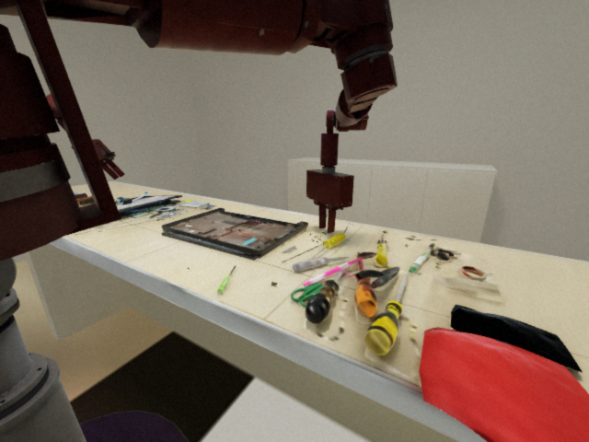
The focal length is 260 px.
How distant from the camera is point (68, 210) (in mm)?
169

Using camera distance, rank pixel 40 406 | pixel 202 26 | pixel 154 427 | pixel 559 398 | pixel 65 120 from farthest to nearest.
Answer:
pixel 154 427, pixel 40 406, pixel 559 398, pixel 202 26, pixel 65 120

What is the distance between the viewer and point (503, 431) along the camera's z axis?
0.804ft

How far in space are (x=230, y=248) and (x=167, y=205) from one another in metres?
0.566

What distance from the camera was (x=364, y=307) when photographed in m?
0.409

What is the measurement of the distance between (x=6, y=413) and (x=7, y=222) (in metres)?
0.513

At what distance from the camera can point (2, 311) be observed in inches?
15.95

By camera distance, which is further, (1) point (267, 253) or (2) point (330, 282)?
(1) point (267, 253)

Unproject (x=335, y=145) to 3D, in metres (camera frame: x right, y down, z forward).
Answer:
(0.108, -0.198, 0.695)

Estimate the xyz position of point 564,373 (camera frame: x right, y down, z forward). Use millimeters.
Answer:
(306, 173, 298)

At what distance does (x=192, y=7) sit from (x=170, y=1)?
15 mm

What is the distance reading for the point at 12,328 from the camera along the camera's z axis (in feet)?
1.424

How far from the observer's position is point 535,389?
0.879 feet

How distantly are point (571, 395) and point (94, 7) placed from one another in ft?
1.759

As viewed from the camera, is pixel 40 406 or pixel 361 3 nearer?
pixel 361 3

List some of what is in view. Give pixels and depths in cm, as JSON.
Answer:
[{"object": "black brown screwdriver", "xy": [321, 305], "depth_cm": 39.8}, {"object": "black rimmed laptop panel", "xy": [234, 252], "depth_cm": 64.5}, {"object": "black cloth", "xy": [495, 329], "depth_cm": 36.5}, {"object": "pink toothbrush", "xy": [369, 254], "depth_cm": 57.1}, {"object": "laptop bottom case", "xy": [218, 226], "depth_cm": 82.2}]

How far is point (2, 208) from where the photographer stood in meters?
0.136

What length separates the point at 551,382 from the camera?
280 mm
